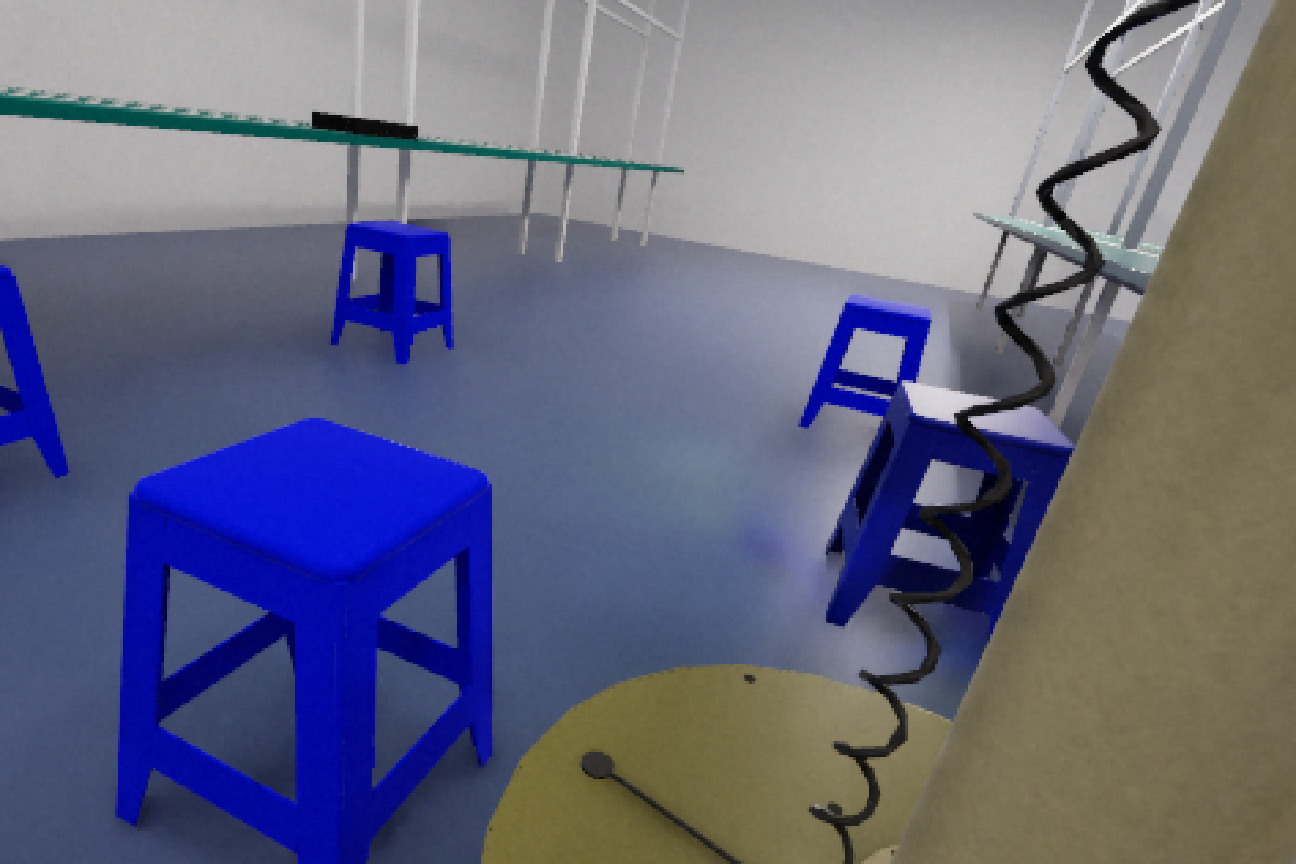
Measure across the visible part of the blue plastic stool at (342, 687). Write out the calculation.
True size ≈ 43.6 cm
Endpoints: (120, 679), (491, 693)
Size in pixels = √((491 - 120)² + (693 - 679)²) = 371 px
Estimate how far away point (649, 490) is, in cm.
200.4
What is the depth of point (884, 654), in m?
1.445
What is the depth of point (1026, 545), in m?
1.365
